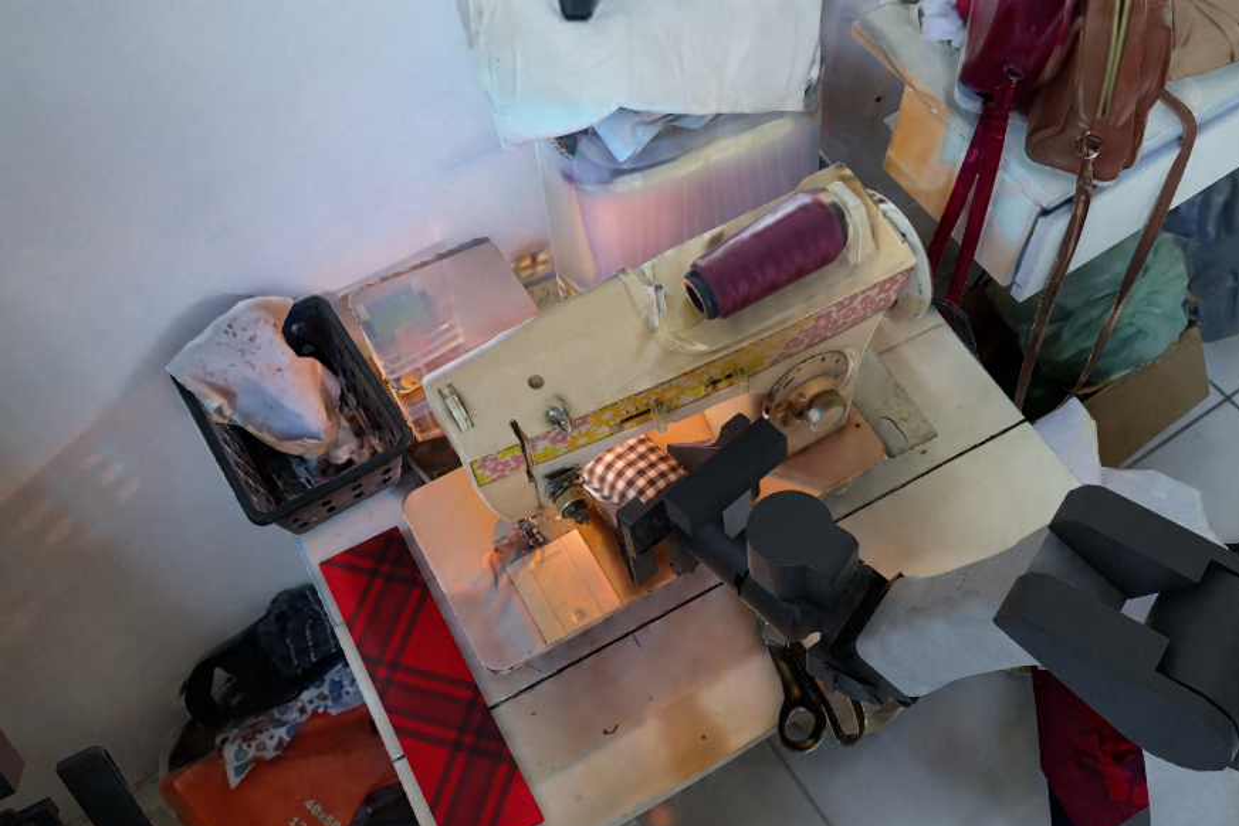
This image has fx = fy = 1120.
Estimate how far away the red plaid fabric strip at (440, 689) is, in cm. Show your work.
Physical span: about 7.2 cm
Opposite edges: (387, 717), (472, 674)
Span in the image = sqrt((472 - 387)^2 + (717 - 674)^2) = 95 px
Distance = focal length * physical span / span in the image = 1120 * 7.2 / 95 = 84.9 cm
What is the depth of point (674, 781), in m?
0.870
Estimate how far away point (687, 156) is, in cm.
89.0
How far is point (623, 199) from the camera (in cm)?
90.4
